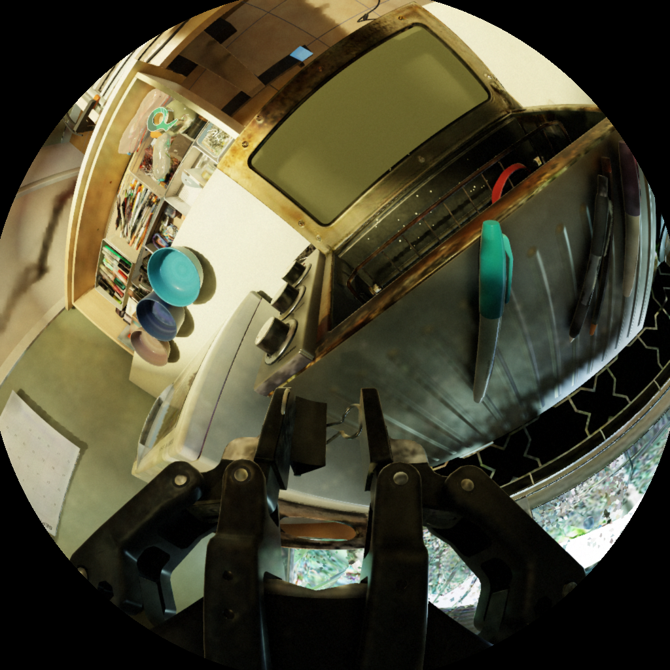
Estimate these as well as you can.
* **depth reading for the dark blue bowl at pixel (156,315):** 43.5 centimeters.
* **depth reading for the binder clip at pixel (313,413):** 10.6 centimeters.
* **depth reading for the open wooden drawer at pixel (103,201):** 36.4 centimeters.
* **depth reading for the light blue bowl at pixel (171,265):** 36.3 centimeters.
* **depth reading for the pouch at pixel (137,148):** 30.2 centimeters.
